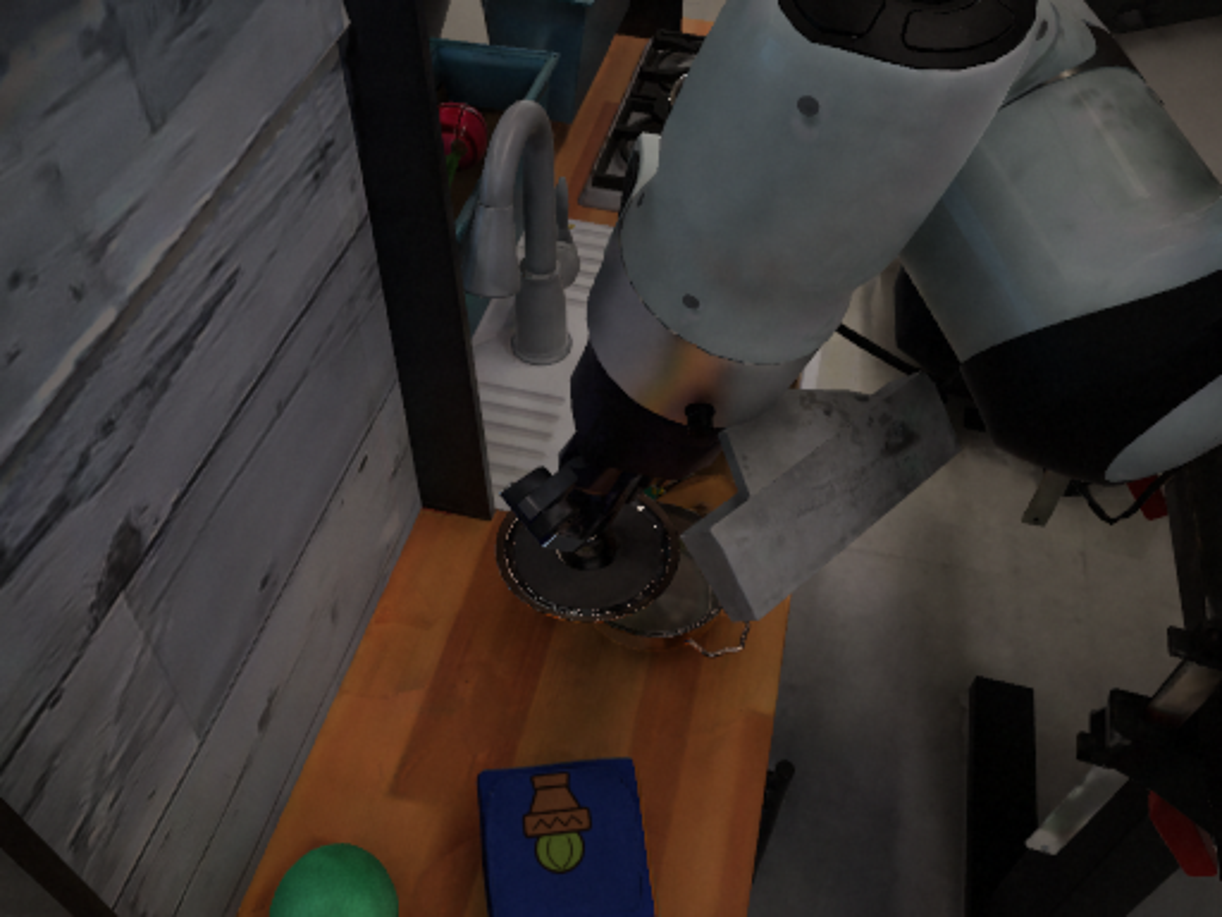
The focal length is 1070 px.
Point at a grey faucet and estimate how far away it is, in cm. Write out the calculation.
Position in the image: (485, 244)
Edge pixels: (508, 109), (508, 298)
Size in pixels = 298 - 109 = 189 px
Actual size ≈ 10.9 cm
Distance from the camera = focal length × actual size / size in pixels = 1070 × 10.9 / 189 = 61.7 cm
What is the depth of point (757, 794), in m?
0.583
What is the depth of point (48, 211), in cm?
30.3
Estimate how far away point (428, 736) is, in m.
0.600
